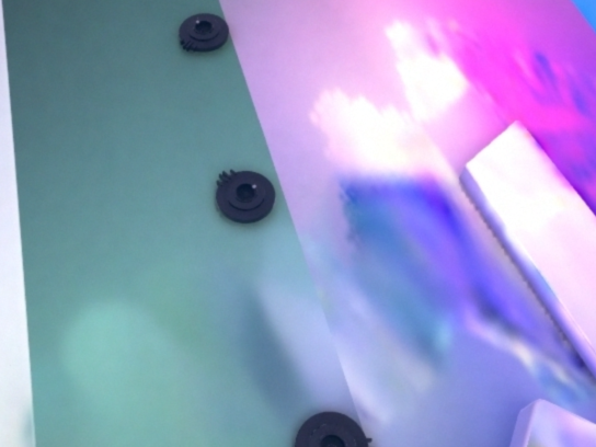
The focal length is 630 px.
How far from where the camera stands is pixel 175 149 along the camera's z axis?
601 millimetres

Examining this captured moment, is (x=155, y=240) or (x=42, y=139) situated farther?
(x=42, y=139)

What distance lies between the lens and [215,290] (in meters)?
0.529

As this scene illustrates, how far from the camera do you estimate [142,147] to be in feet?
1.971

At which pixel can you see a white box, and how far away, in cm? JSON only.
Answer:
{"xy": [568, 251], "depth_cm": 54.2}

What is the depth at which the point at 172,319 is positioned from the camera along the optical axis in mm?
514

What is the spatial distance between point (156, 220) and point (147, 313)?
9.0 cm

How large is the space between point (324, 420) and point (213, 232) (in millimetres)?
188

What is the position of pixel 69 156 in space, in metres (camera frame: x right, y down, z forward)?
(-0.219, -0.065, 0.591)

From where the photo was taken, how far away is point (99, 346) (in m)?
0.499

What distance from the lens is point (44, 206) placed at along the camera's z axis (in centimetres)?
56.1

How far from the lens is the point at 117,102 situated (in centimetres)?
62.7

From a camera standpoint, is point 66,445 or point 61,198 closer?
point 66,445

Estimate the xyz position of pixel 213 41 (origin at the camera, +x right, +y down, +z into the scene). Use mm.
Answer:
(-91, -195, 667)

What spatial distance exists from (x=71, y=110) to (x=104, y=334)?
0.245 metres

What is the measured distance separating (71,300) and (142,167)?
0.476 feet

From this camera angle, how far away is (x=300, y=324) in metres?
0.518

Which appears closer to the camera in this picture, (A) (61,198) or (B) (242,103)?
(A) (61,198)
